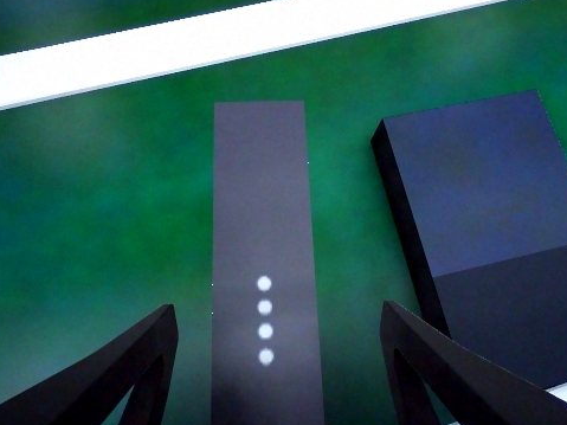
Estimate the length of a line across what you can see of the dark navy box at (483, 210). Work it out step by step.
Actual span ≈ 17.0 cm
Edge pixels: (439, 107), (557, 384)
Span in the image = sqrt((557 - 439)^2 + (384 - 107)^2) = 301 px
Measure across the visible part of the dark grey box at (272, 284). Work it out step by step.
Actual span ≈ 3.5 cm
Edge pixels: (211, 284), (315, 284)
Span in the image = 315 - 211 = 104 px
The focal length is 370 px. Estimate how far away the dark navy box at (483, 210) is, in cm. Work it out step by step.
Distance = focal length * actual span / span in the image = 370 * 17.0 / 301 = 20.9 cm
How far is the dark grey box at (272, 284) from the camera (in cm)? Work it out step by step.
Distance = focal length * actual span / span in the image = 370 * 3.5 / 104 = 12.5 cm
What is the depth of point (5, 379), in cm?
21.5
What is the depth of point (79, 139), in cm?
25.3
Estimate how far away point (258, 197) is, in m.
0.13
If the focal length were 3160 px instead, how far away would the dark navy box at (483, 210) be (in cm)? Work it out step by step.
Distance = focal length * actual span / span in the image = 3160 * 17.0 / 301 = 178.5 cm
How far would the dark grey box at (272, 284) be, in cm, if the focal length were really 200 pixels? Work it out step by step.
Distance = focal length * actual span / span in the image = 200 * 3.5 / 104 = 6.7 cm
